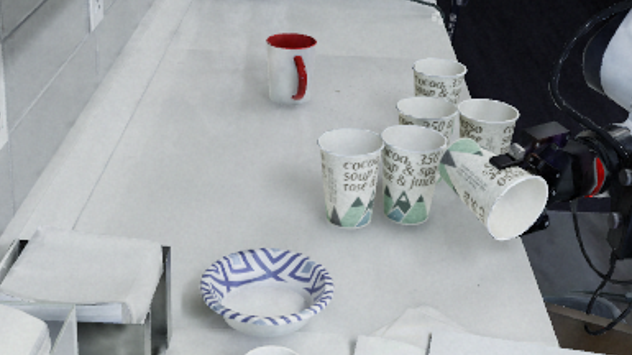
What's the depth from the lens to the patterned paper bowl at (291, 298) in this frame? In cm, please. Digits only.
111.8

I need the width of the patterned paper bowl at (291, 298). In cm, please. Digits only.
14.8

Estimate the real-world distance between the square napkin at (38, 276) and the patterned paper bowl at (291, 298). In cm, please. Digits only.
31.9

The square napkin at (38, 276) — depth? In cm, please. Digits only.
91.0

